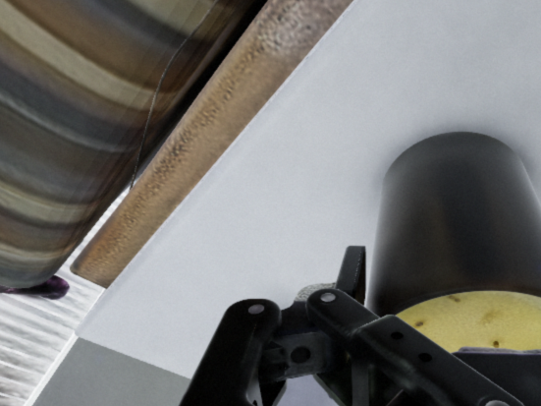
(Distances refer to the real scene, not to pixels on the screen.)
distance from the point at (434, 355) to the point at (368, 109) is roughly 14.3 centimetres
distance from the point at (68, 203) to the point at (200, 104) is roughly 16.1 centimetres
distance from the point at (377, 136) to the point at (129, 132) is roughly 18.6 centimetres
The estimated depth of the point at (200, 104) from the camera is 26.3 centimetres.
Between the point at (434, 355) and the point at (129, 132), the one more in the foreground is the point at (434, 355).
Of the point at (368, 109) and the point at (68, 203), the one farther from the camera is the point at (68, 203).
